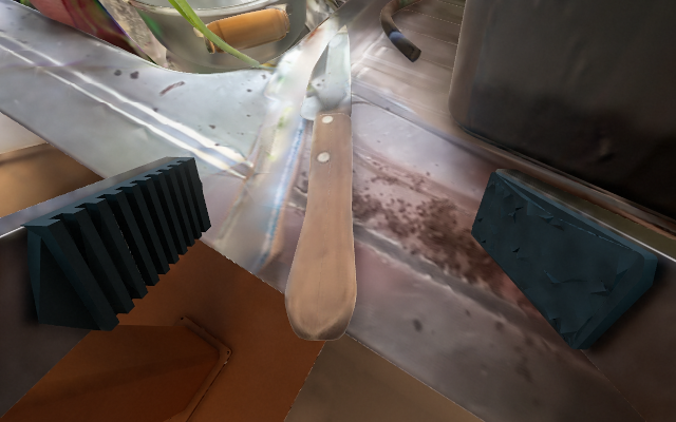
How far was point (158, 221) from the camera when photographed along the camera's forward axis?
0.192 feet

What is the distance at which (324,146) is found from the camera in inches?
5.17

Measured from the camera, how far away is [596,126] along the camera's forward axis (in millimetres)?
115

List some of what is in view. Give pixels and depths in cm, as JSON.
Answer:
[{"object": "wooden handled kitchen knife", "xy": [321, 260], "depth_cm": 9.8}, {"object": "green leafy plant", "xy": [186, 11], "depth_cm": 14.5}, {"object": "dark curved rod", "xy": [407, 50], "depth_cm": 19.1}]

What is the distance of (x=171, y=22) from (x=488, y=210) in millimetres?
333

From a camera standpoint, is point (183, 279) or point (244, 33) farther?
point (183, 279)

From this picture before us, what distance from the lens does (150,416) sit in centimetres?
42.8

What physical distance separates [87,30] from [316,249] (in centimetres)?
30.7

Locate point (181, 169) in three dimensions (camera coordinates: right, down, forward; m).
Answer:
(-0.043, -0.011, 0.066)

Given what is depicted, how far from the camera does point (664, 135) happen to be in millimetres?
103

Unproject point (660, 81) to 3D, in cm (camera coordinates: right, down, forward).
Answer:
(12.2, -4.9, 9.0)

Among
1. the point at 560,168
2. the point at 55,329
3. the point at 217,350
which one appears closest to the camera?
the point at 55,329

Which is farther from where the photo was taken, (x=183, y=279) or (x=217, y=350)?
(x=183, y=279)

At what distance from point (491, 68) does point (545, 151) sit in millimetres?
62

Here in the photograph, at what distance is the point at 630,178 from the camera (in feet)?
0.416

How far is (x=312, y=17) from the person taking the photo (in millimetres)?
359

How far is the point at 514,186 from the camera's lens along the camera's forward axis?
6.2cm
